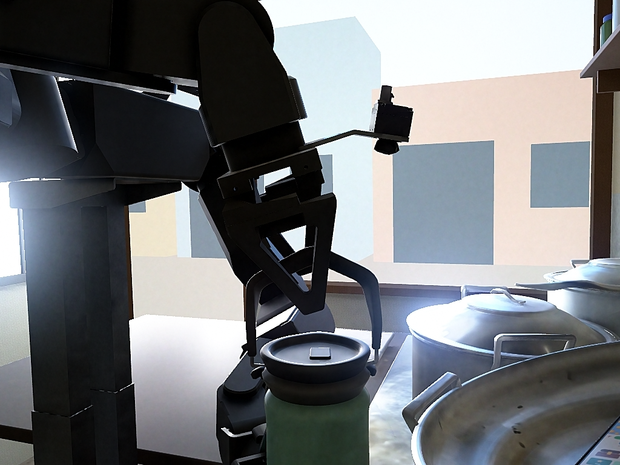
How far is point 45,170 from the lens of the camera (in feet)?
1.910

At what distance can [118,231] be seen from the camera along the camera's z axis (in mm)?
810

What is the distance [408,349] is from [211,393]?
0.556 meters

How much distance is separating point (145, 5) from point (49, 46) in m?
0.062

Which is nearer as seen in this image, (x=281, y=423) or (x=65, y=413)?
(x=281, y=423)

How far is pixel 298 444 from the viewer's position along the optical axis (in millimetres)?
358

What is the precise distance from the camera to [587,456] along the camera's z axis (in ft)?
1.176

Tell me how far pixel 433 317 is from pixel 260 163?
0.450 meters

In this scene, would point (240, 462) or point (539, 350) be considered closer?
point (240, 462)

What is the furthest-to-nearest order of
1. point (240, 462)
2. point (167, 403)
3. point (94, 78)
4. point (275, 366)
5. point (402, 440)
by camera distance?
1. point (167, 403)
2. point (402, 440)
3. point (240, 462)
4. point (275, 366)
5. point (94, 78)

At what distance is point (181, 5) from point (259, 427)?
1.313 ft

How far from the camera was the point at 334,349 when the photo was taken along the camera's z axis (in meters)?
0.407

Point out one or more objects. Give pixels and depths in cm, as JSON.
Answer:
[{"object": "large metal pot", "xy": [421, 401], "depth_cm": 42.0}, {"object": "green cylindrical container", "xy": [304, 416], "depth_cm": 35.5}, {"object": "steel spatula", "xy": [548, 286], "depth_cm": 66.3}]

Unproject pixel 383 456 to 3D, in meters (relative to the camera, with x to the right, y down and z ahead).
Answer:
(0.095, 0.289, 0.630)

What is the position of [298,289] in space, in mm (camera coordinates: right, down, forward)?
(-8, 37, 313)

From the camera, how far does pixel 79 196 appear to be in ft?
2.189

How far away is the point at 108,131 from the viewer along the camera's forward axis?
0.607m

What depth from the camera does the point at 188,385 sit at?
1363 millimetres
